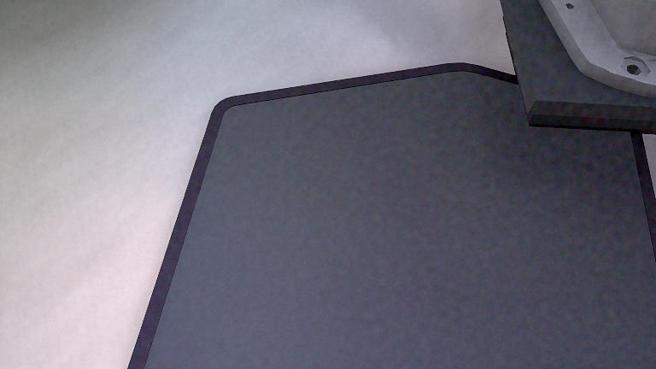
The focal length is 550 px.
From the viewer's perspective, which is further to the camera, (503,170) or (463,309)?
(503,170)

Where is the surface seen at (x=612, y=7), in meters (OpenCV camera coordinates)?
(0.167, -0.104, 0.320)

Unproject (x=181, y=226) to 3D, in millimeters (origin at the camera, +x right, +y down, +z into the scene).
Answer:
(-96, 28, 359)

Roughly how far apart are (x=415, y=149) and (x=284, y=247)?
0.127m

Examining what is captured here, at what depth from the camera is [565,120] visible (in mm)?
416

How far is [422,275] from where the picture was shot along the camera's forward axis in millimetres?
357

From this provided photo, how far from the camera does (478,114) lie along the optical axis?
434 mm

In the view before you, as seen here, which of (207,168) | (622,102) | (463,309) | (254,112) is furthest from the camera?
(254,112)

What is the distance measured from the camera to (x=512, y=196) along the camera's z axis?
39.5 centimetres

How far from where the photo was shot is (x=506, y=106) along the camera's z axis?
0.441 m

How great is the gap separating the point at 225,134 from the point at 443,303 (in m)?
0.195

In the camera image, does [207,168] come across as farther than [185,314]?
Yes

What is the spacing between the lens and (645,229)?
390mm

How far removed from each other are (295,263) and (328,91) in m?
0.149

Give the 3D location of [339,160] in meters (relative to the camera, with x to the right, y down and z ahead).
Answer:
(0.008, -0.018, 0.399)

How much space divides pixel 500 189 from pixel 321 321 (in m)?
0.165

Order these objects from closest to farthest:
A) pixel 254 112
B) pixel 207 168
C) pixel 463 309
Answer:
pixel 463 309, pixel 207 168, pixel 254 112

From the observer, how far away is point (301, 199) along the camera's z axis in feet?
1.244

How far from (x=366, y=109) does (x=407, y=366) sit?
7.72 inches

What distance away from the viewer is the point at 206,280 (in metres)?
0.343

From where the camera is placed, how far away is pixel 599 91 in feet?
1.032

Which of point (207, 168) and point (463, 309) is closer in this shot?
point (463, 309)

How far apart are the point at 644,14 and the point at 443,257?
18.4 centimetres
